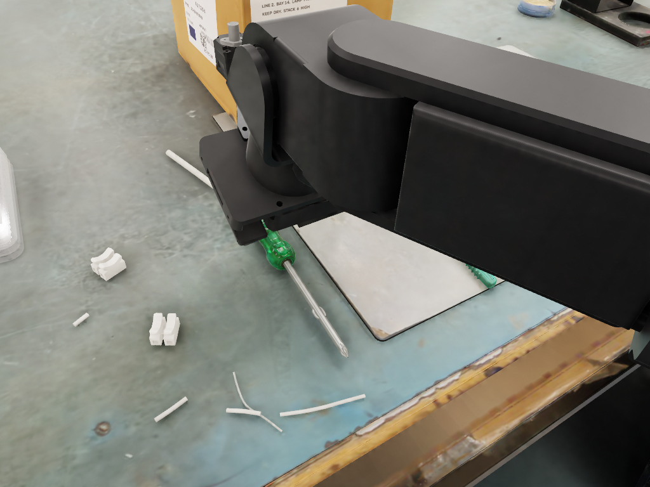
Find the distance between the connector @ x=101, y=266 and the camera. Use inches.
16.5 inches
So is the white terminal block @ x=173, y=324 further from the camera than 30 inches, would you say? True or false?
false
From the camera, how far is the green handled screwdriver @ x=282, y=249 in inches?
17.1 inches
Which is closest to the camera between the long white tube @ x=188, y=167 and pixel x=637, y=118?
pixel x=637, y=118
